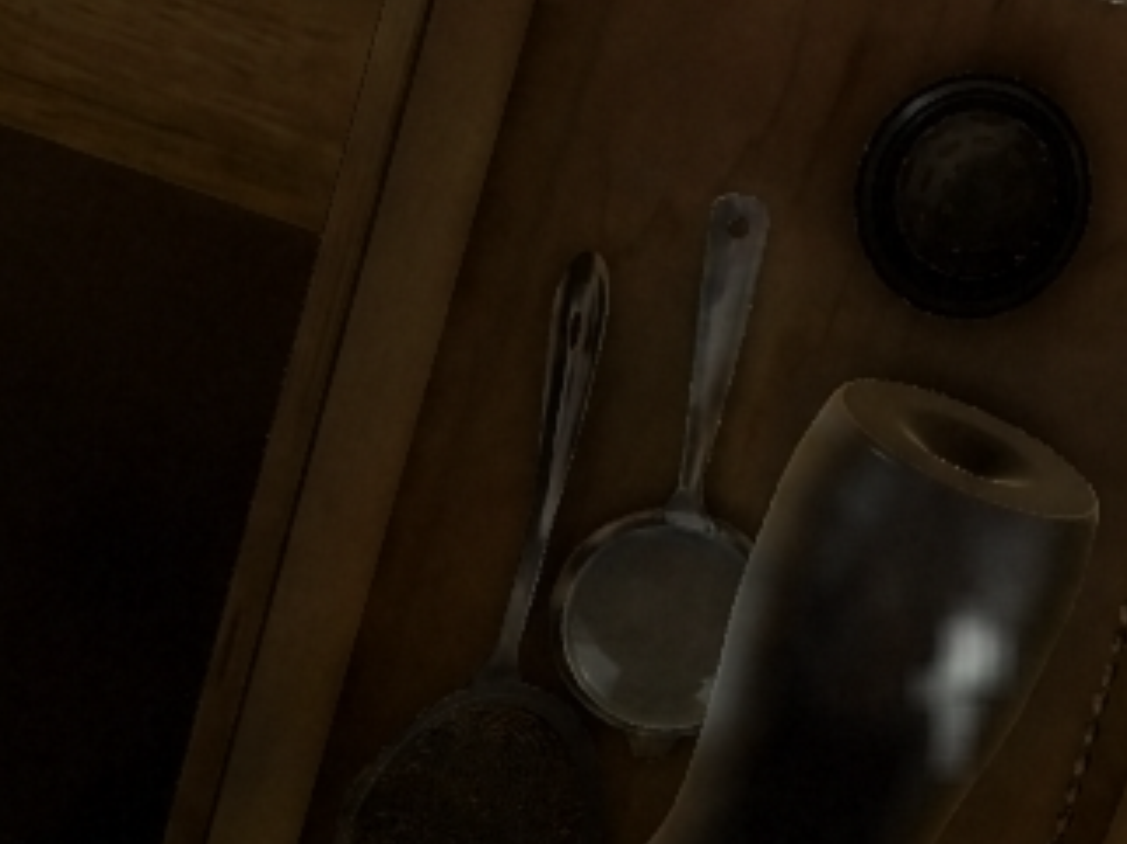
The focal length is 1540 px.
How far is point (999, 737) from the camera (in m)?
0.403
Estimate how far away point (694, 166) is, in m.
0.453
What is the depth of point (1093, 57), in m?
0.433
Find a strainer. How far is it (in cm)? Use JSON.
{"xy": [498, 681], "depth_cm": 45.8}
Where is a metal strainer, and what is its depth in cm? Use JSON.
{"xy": [603, 625], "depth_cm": 44.8}
